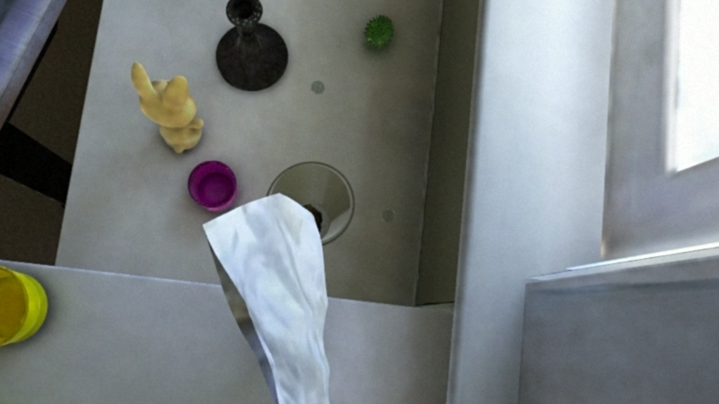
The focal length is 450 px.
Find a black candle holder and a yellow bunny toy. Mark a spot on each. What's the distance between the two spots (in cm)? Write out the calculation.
Black candle holder: at (255, 44), depth ≈ 55.5 cm
Yellow bunny toy: at (169, 100), depth ≈ 46.8 cm
Offset across the image ≈ 12.9 cm
Depth offset = 55.5 − 46.8 = 8.7 cm
Distance = √(offset across the image² + depth offset²) = √(12.9² + 8.7²) = 15.6 cm
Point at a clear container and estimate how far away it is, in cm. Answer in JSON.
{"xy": [296, 183], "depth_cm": 51.1}
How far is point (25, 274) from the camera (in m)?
0.338
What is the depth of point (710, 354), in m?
0.150
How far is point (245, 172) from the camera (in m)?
0.577
